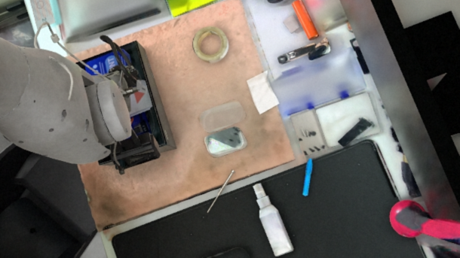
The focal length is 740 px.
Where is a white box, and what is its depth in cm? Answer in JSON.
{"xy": [361, 104], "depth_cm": 116.2}
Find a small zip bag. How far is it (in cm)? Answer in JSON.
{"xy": [261, 92], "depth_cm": 119.9}
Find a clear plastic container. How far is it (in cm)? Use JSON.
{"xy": [219, 115], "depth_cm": 120.7}
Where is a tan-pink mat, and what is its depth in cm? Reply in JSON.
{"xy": [192, 76], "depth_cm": 122.8}
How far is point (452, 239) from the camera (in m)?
1.076
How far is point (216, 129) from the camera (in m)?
1.204
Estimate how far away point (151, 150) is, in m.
1.071
